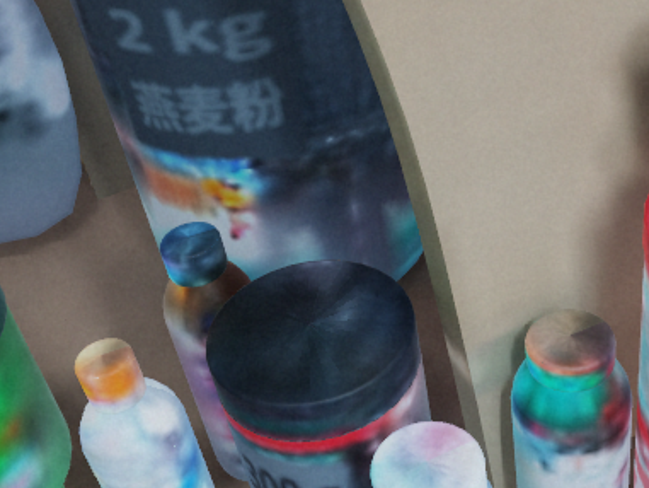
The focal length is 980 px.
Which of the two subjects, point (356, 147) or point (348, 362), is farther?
point (356, 147)

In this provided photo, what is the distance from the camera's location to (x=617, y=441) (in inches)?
14.88

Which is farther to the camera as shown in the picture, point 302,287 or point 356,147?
point 356,147

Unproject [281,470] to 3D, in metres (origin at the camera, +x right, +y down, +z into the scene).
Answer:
(-0.016, 0.087, 0.380)

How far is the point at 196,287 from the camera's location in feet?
1.38

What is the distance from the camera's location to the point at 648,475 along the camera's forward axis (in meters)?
0.37

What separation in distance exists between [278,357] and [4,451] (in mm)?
103

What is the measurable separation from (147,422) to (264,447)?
0.159 feet

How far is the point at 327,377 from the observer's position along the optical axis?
361mm

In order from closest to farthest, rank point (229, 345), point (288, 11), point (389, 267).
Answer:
point (229, 345) < point (288, 11) < point (389, 267)

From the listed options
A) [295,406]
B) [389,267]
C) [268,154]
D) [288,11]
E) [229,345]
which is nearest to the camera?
[295,406]

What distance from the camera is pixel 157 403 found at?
1.292 ft

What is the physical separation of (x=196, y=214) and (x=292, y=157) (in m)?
0.07

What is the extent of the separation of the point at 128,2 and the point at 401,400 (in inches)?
8.88

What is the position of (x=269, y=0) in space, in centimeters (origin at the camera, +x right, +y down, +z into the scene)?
(-2.5, -11.0, 45.3)

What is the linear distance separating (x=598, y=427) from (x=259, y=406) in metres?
0.13

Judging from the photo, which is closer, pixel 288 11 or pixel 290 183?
pixel 288 11

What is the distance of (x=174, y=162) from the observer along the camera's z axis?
0.52 m

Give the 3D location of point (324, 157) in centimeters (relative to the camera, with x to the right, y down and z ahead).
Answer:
(0.0, -4.4, 50.8)

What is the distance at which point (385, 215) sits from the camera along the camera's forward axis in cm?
55.0

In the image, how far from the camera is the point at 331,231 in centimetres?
53.6

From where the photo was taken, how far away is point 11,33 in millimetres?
573

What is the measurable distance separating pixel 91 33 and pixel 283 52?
0.334 feet
